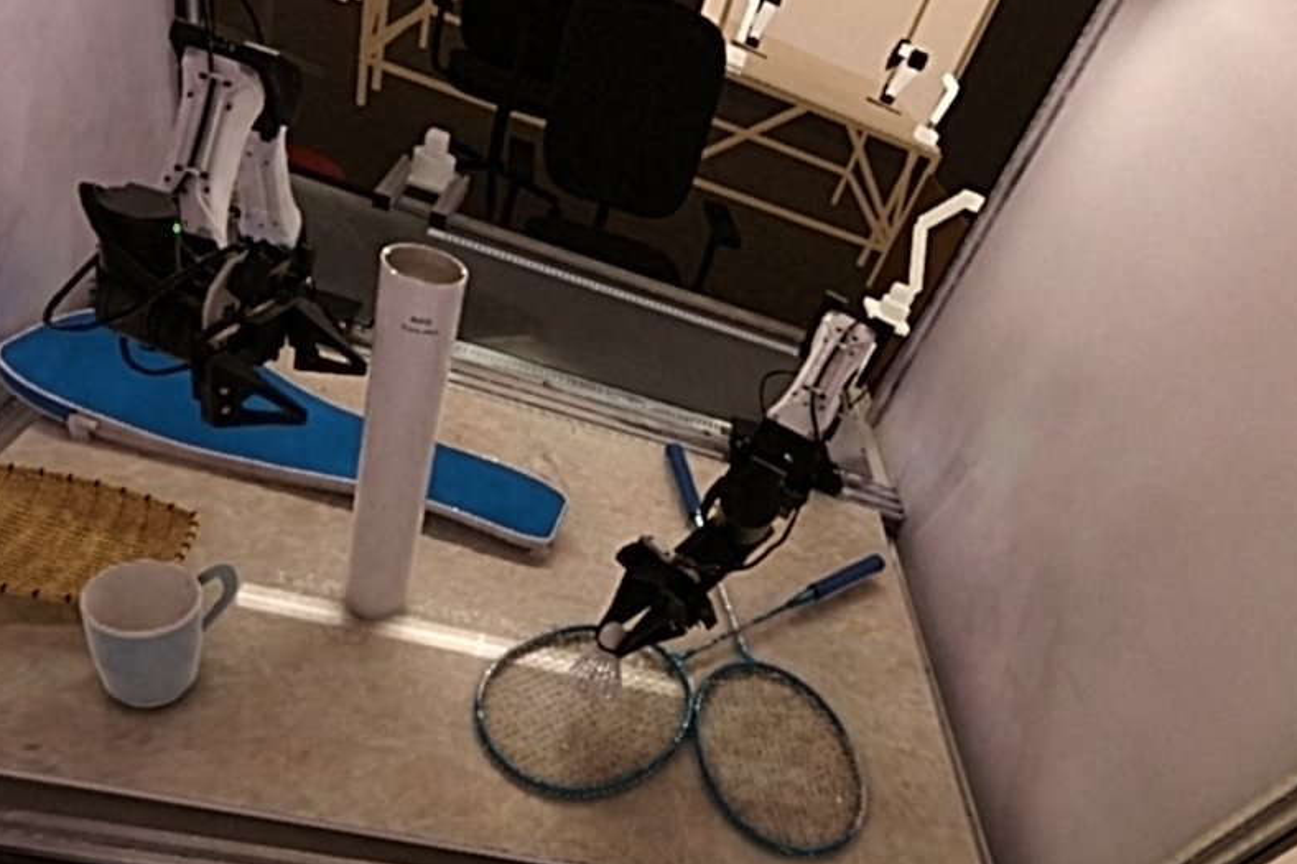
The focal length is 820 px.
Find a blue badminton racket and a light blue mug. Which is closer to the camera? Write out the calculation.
Blue badminton racket: at (871, 565), depth ≈ 119.9 cm
Light blue mug: at (120, 614), depth ≈ 71.1 cm
Depths: 71.1 < 119.9
Closer: light blue mug
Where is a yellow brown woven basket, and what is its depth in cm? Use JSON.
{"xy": [71, 512], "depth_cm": 82.2}
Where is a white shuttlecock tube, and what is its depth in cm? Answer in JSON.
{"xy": [402, 423], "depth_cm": 71.5}
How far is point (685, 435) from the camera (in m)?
1.35
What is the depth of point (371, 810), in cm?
72.2
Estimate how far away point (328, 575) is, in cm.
89.2
